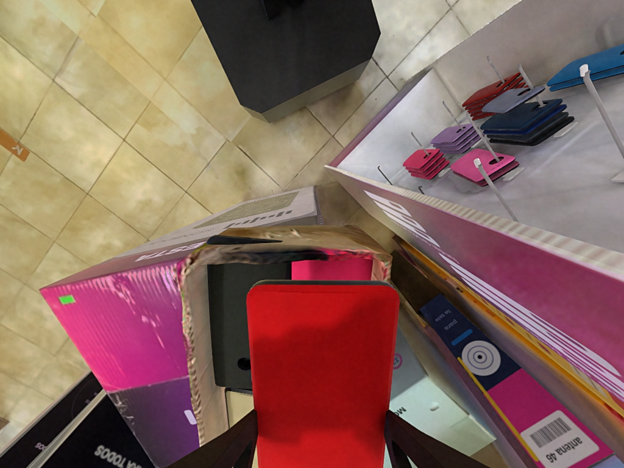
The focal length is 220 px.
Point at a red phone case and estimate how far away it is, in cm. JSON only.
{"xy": [303, 376], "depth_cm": 11.6}
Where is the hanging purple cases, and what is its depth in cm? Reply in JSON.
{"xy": [451, 133], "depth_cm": 70.5}
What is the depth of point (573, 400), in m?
0.567
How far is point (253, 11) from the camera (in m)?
0.809
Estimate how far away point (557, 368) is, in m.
0.494
